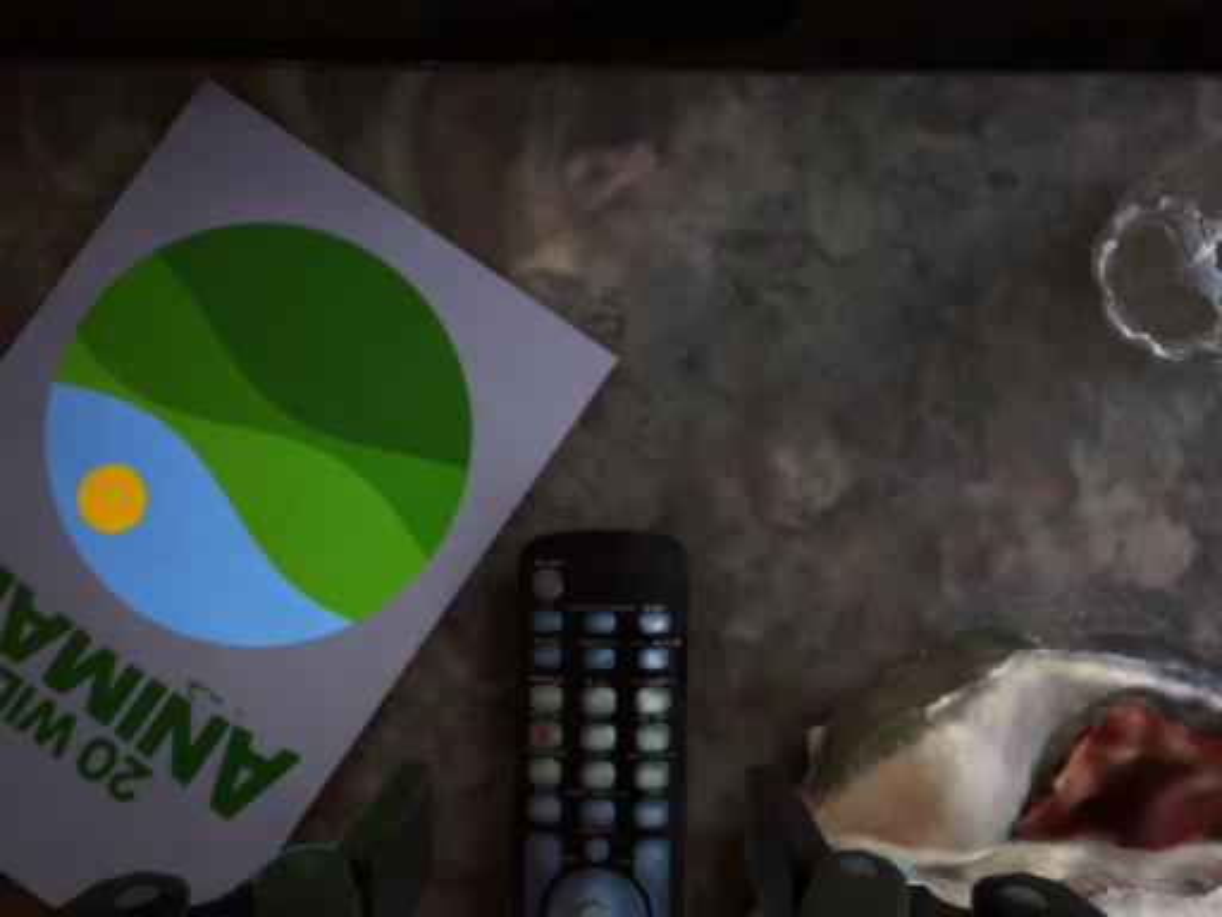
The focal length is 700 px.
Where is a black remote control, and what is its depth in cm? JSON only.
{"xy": [621, 743], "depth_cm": 18.1}
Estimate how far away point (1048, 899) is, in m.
0.087
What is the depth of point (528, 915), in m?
0.180
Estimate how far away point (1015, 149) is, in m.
0.218
